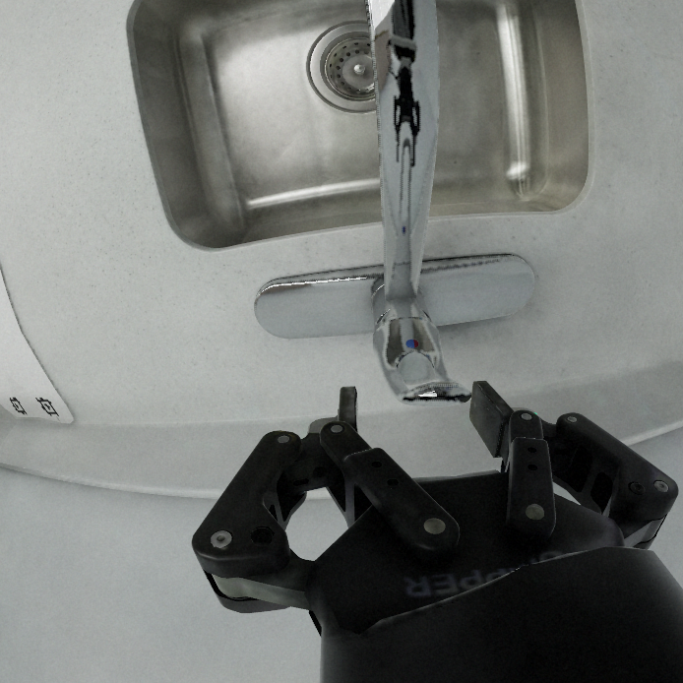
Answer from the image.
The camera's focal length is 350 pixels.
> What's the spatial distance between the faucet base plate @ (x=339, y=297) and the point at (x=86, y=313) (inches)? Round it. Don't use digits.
Eleven inches.
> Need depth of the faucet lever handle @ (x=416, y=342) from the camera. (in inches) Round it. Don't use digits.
Eight inches.
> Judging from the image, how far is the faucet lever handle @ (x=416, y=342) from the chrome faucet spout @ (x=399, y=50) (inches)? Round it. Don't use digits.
Six inches.
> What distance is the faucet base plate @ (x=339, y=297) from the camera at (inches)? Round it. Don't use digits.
Eleven inches.
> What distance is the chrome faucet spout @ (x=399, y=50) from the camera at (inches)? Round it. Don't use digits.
Four inches.
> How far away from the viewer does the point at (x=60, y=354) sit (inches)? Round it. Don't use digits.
Fourteen inches.
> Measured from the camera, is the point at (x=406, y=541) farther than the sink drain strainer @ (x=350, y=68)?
No.
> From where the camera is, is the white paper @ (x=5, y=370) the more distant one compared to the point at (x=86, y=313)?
Yes.
